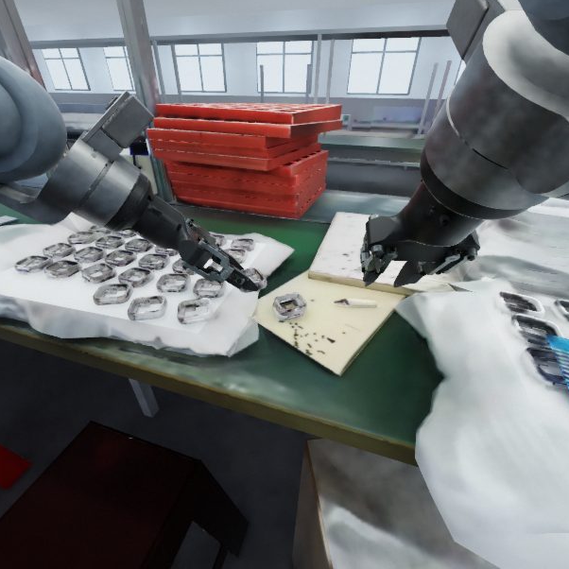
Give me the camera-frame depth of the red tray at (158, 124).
around 78.4 cm
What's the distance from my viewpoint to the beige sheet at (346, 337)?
around 41.9 cm
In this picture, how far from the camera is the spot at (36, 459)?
around 95.3 cm
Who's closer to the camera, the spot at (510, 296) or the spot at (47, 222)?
the spot at (47, 222)
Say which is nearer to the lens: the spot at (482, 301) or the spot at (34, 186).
the spot at (482, 301)
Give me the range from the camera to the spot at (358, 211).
around 91.4 cm
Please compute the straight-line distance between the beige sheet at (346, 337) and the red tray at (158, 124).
around 78.9 cm
